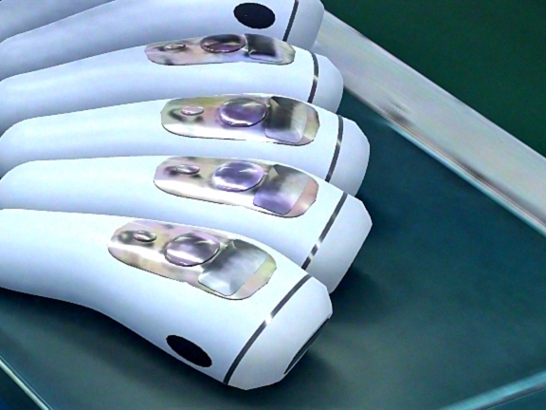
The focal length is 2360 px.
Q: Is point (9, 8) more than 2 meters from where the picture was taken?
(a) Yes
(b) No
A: b
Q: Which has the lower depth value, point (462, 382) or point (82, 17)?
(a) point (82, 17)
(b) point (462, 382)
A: b
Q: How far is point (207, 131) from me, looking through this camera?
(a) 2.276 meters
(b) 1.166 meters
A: b
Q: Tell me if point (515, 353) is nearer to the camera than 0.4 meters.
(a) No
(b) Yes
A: a
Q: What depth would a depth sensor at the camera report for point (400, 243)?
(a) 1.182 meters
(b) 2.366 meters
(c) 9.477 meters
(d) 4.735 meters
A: a
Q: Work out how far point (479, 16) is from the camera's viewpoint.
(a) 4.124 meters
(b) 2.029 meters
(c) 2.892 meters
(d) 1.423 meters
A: d
